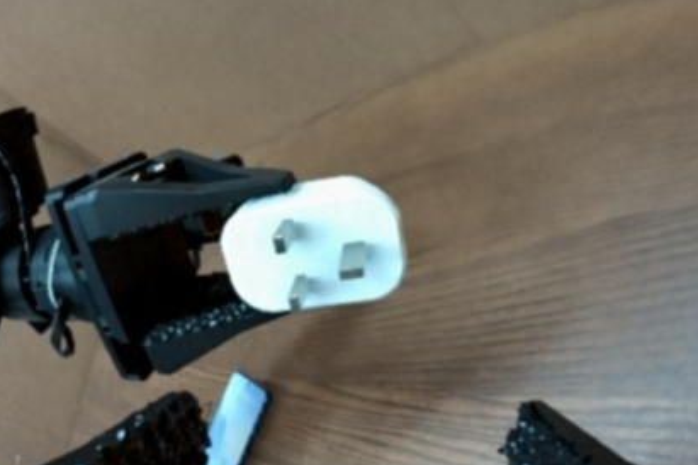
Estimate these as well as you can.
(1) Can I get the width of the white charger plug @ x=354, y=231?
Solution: 4.8 centimetres.
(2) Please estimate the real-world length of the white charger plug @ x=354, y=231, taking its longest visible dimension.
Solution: 6.8 centimetres.
